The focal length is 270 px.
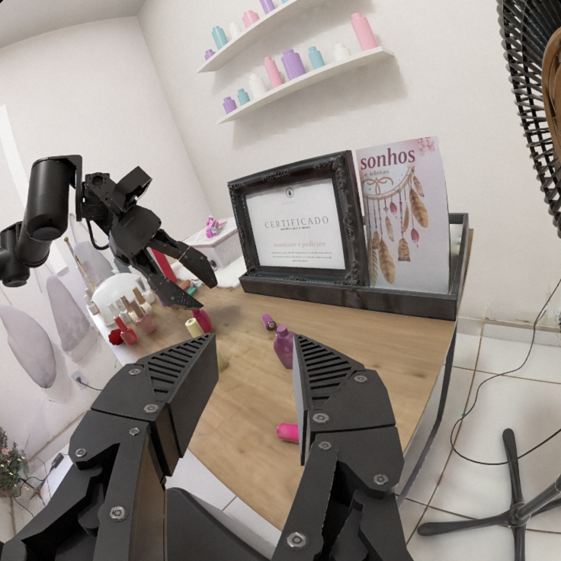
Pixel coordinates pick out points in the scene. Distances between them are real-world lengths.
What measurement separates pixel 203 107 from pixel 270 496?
5.809ft

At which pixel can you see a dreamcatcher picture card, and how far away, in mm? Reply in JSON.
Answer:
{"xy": [400, 258], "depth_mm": 347}

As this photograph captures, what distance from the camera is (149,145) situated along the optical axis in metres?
1.508

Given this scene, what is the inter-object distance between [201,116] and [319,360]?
1754mm

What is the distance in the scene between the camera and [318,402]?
0.079 meters

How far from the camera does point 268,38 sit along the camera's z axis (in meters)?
0.889

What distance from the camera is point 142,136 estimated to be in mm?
1459

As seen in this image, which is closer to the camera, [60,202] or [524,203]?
[60,202]

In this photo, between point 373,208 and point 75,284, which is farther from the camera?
point 75,284

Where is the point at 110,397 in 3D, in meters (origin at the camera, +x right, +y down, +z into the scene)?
(-0.055, 0.038, 0.071)

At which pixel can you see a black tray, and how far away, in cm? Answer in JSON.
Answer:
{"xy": [409, 304], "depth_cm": 32.7}

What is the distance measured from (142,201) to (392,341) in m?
1.694

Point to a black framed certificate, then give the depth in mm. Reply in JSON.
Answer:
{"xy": [286, 224], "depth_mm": 448}

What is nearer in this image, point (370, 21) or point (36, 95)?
point (370, 21)

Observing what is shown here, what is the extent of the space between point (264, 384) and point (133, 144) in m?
1.753

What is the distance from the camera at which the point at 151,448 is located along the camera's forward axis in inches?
2.39

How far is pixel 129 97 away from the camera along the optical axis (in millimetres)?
1324

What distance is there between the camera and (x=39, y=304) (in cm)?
111.2

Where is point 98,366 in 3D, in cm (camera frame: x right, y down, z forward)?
(-114.3, 53.6, 139.2)

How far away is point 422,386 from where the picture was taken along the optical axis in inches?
9.47
